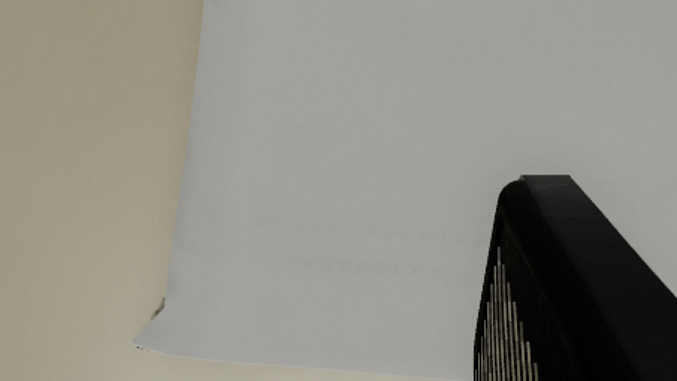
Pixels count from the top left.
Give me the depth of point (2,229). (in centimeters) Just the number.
15.4

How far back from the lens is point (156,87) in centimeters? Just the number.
14.2

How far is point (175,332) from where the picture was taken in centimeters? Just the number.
16.3

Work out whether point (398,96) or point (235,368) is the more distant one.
point (235,368)

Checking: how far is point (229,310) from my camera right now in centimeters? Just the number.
15.9

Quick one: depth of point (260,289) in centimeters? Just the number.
15.7

